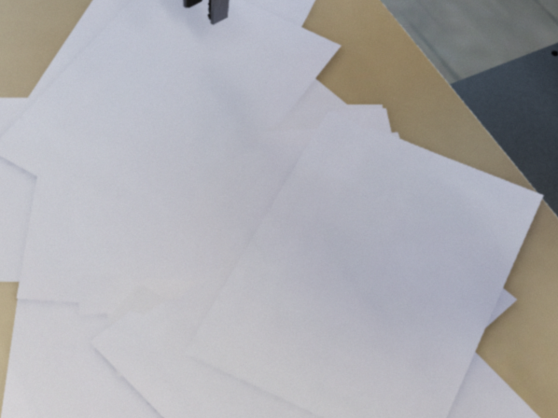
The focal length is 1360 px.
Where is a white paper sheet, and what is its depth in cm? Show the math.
Location: (421, 257)
Edge pixels: (260, 225), (484, 330)
Apparent size = √((484 − 260)² + (330 − 225)²) = 247 px
True size ≈ 20.9 cm
Distance = focal length × true size / apparent size = 1360 × 20.9 / 247 = 115.1 cm
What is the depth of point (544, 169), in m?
1.679
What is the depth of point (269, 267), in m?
1.180
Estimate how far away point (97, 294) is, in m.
1.171
